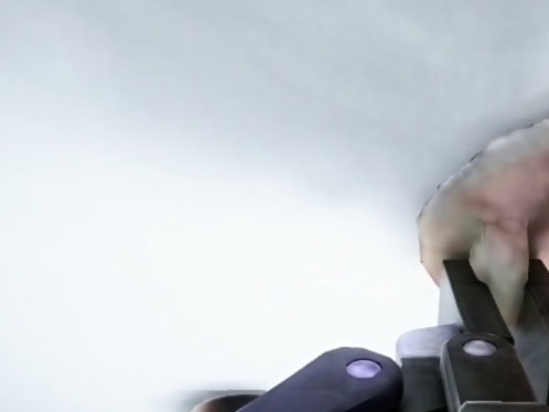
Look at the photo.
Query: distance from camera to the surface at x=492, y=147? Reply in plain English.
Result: Depth: 136 millimetres.
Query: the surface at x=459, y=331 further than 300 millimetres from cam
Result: No
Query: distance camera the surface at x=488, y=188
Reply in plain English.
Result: 144 millimetres from the camera.
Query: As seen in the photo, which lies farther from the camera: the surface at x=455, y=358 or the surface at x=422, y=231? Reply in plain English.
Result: The surface at x=422, y=231 sits farther back.
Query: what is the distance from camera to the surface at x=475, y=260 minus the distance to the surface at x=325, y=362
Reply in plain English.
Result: by 35 millimetres
